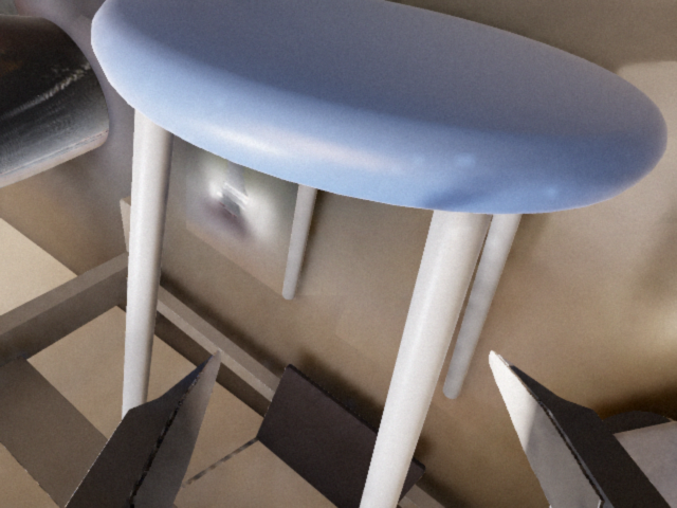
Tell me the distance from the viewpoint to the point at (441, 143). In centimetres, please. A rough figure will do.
about 13 cm
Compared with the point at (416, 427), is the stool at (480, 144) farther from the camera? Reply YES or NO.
NO
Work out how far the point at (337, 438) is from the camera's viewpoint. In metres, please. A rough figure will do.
about 0.69 m
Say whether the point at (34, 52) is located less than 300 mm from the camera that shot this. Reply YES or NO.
NO
